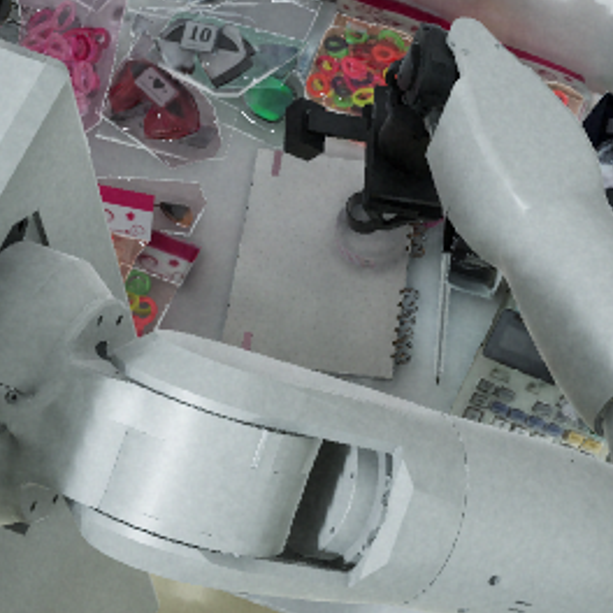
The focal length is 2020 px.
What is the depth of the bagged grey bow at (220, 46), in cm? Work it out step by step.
True span ~ 15.1 cm
Edges: (134, 55), (306, 38)
Span in pixels = sqrt((306 - 134)**2 + (55 - 38)**2) = 173 px
Distance from the camera = focal length * true span / span in pixels = 2020 * 15.1 / 173 = 176.3 cm
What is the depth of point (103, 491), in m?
1.030
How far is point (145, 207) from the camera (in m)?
1.689
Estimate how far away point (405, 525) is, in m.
1.096
